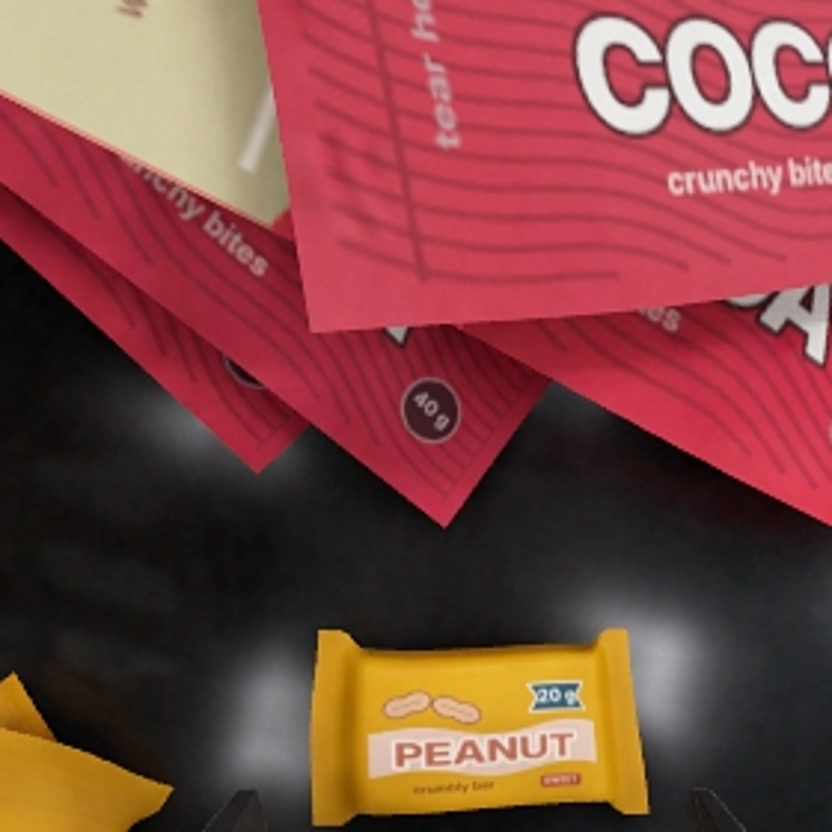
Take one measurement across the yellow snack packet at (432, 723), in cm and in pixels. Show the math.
Real size ≈ 7.2 cm
Edge pixels: (312, 728), (635, 716)
Size in the image = √((635 - 312)² + (728 - 716)²) = 323 px
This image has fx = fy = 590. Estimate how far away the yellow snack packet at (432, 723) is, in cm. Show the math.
Depth = focal length · real size / size in the image = 590 · 7.2 / 323 = 13.2 cm
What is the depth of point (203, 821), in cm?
14.1
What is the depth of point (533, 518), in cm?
14.4
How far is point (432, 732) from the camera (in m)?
0.128
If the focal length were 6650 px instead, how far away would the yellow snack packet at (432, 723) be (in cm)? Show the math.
Depth = focal length · real size / size in the image = 6650 · 7.2 / 323 = 148.2 cm
